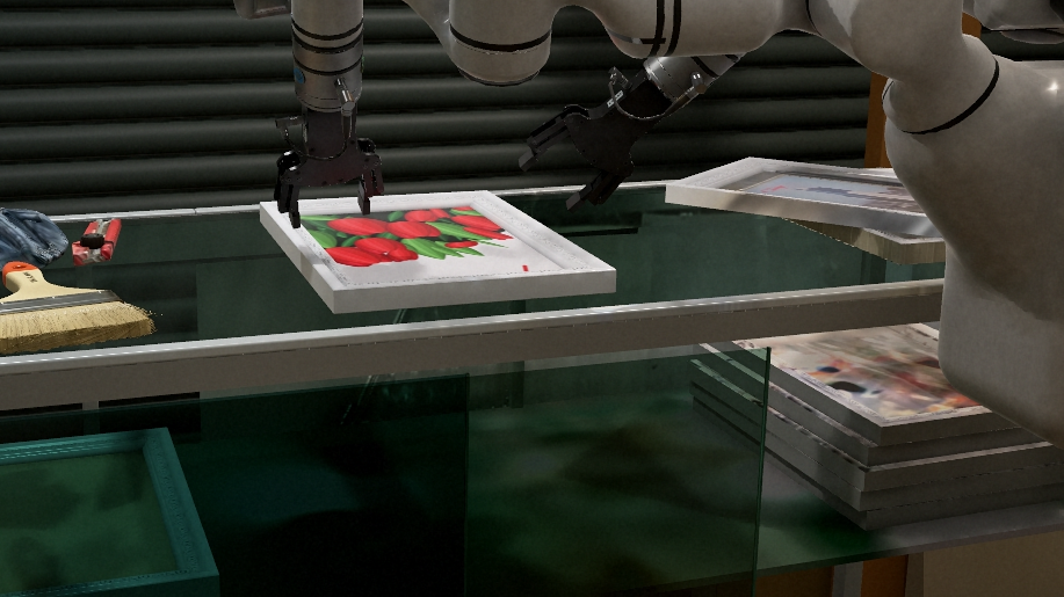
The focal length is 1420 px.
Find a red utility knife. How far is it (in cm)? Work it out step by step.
Position in the image: (87, 250)
Edge pixels: (72, 244), (117, 239)
Size in pixels = sqrt((117 - 72)^2 + (244 - 239)^2) = 45 px
Real size: about 4.5 cm
Distance = focal length * real size / size in pixels = 1420 * 4.5 / 45 = 142.0 cm
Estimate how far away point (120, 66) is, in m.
2.939
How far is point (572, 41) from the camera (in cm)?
327.5
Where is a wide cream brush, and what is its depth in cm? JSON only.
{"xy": [44, 317], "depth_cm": 108.8}
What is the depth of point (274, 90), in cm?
306.1
